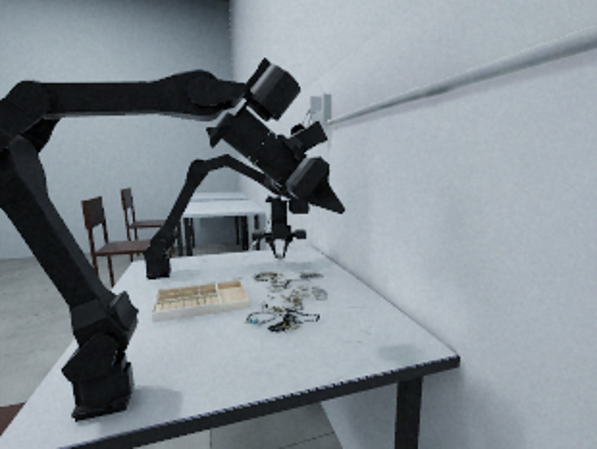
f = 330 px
[request] Determine whether the point at (205, 422) or the jewelry tray near (210, 303) is closer to the camera.
[reply] The point at (205, 422).
[request] Is the point at (39, 197) out past 700 mm from the camera? True or false?
[reply] False.
[request] Compared to the point at (326, 168), how much farther from the lens is the point at (25, 347), in mm?
[reply] 1736 mm.
